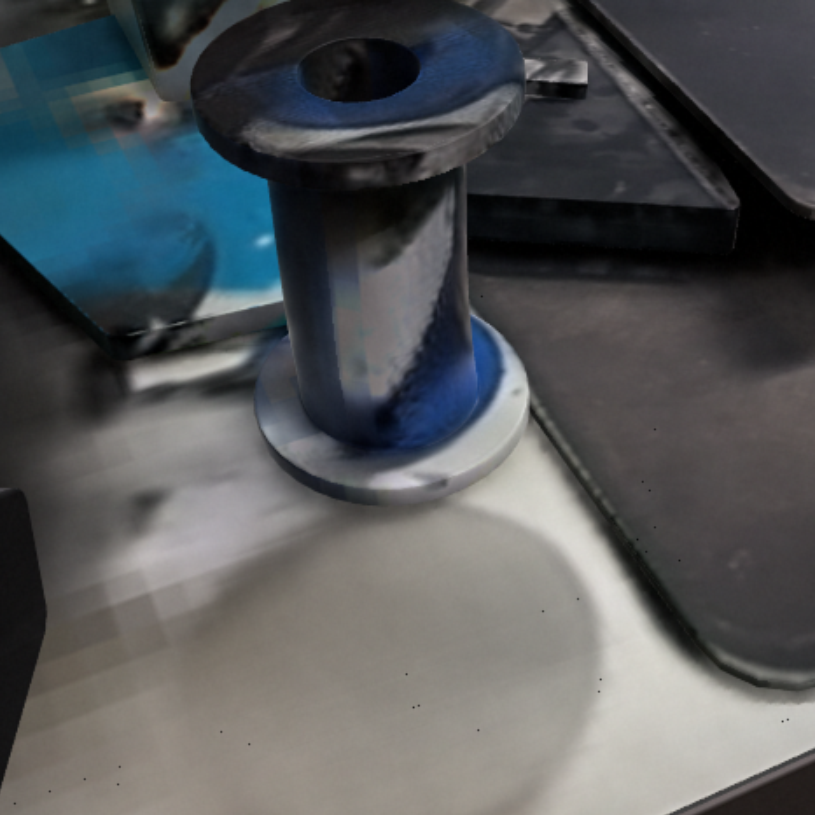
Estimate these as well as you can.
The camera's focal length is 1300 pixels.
**Relative move from jaws to the spot at [583, 74]? Answer in a sentence.**
To land the fingertips on the spot at [583, 74], translate the gripper 2.0 centimeters right, 1.3 centimeters up and 15.2 centimeters forward.

**Looking at the image, how far left or right of the fingertips is the metal spool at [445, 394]? Answer in a sentence.**
Centering the tool tip on the metal spool calls for a sideways translation of 0.4 centimeters left.

**Figure out whether the spot at [217, 298] lies left or right of the hand. Answer in a sentence.**
For alignment with the spot at [217, 298], the direction of travel is left.

**Going 20 centimeters along the direction the fingers point: short of the metal spool still?**
no

